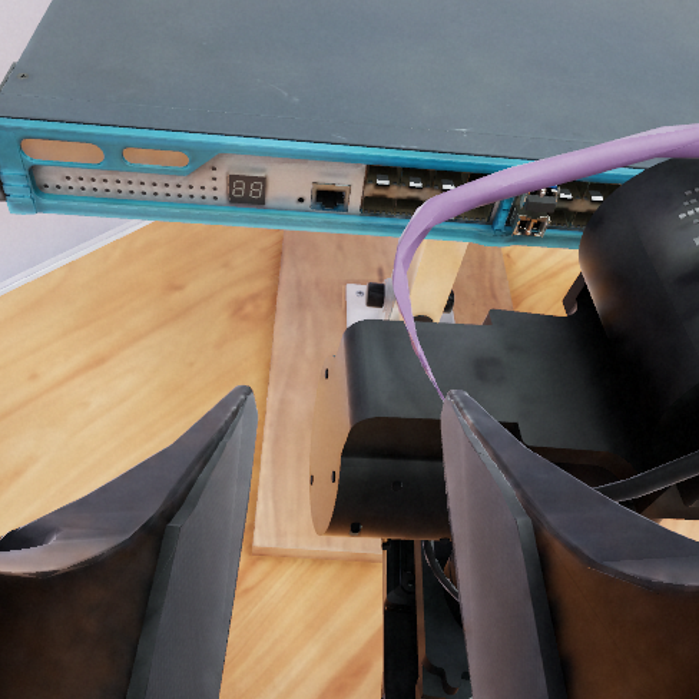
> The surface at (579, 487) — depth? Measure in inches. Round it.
~4 inches
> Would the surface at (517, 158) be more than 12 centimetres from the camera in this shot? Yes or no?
yes
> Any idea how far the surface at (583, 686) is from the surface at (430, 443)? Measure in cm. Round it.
~12 centimetres
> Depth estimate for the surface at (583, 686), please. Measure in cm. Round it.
~7 centimetres
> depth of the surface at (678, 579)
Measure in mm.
~55 millimetres
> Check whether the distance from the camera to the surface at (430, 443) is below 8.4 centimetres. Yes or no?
no
